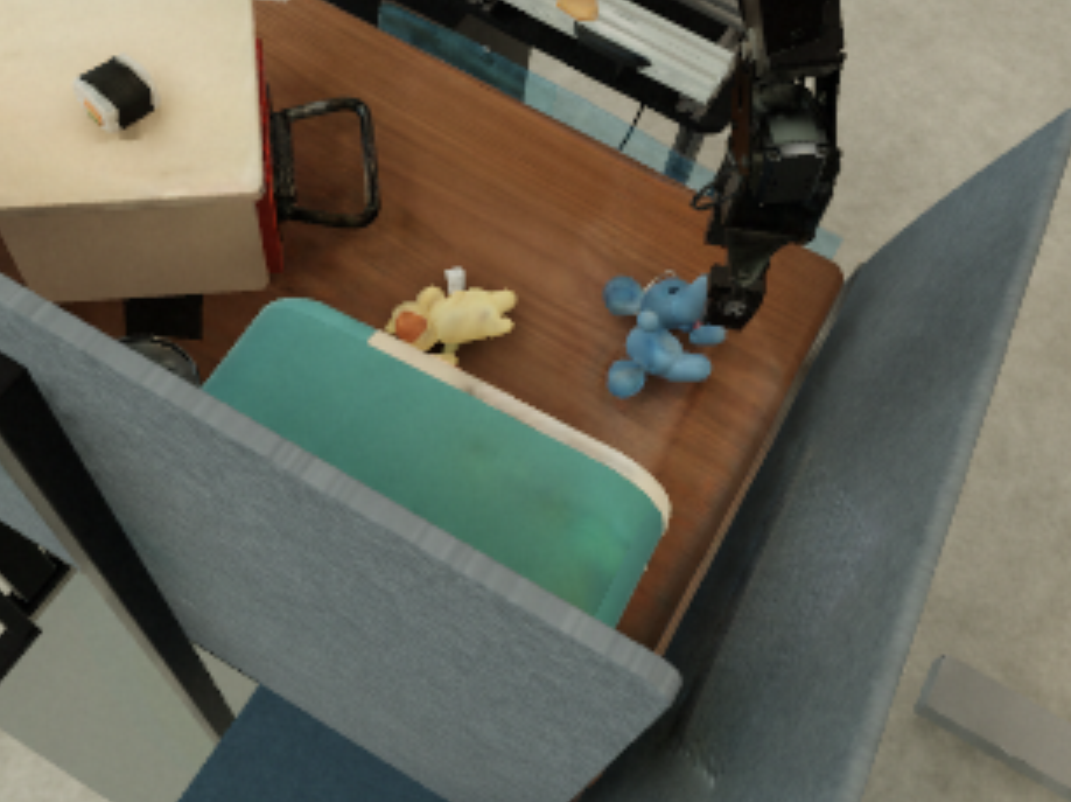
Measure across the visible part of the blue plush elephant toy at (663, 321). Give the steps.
True span ≈ 6.4 cm
Opposite edges: (660, 277), (668, 377)
Apparent span = √((668 − 660)² + (377 − 277)²) = 100 px
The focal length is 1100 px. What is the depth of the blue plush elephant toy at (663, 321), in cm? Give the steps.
Distance = focal length × true span / apparent span = 1100 × 6.4 / 100 = 70.4 cm
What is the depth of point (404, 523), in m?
0.313
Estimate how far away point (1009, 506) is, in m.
1.406
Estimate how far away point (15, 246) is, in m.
0.594
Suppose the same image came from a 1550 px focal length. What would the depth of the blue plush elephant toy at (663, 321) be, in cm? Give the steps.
Distance = focal length × true span / apparent span = 1550 × 6.4 / 100 = 99.2 cm
